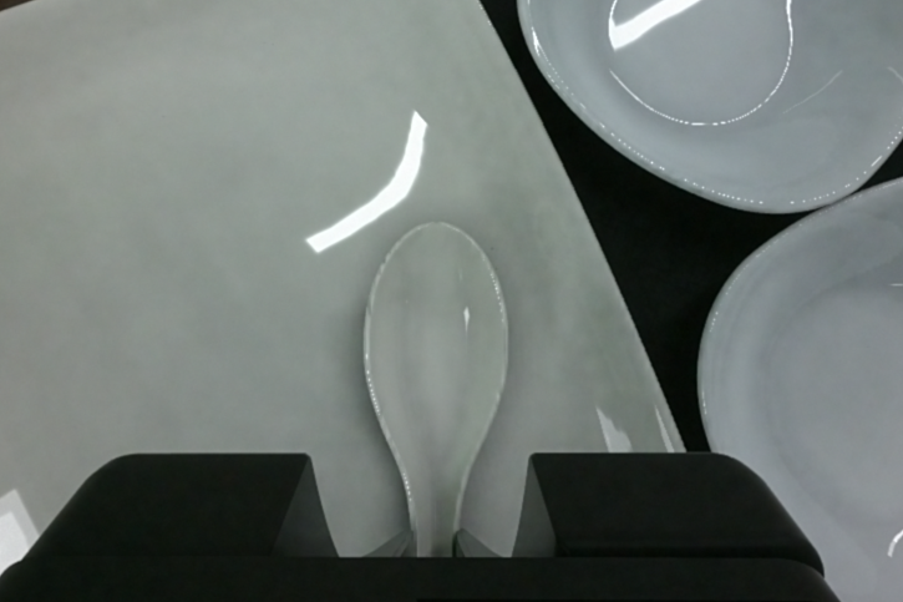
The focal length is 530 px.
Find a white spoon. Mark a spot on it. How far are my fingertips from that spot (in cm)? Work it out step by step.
Where the fingertips would meet: at (432, 542), depth ≈ 14.5 cm
White spoon: at (447, 299), depth ≈ 15.4 cm
Forward = object depth - fingertip depth = 15.4 - 14.5 = 0.9 cm
Right of the fingertips ≈ 0.4 cm
Down from the fingertips ≈ -6.6 cm
Straight-line distance = √(forward² + right² + down²) = √(0.9² + 0.4² + (-6.6)²) = 6.7 cm
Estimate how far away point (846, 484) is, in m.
0.164
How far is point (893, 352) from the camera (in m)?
0.169
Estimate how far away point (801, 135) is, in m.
0.168
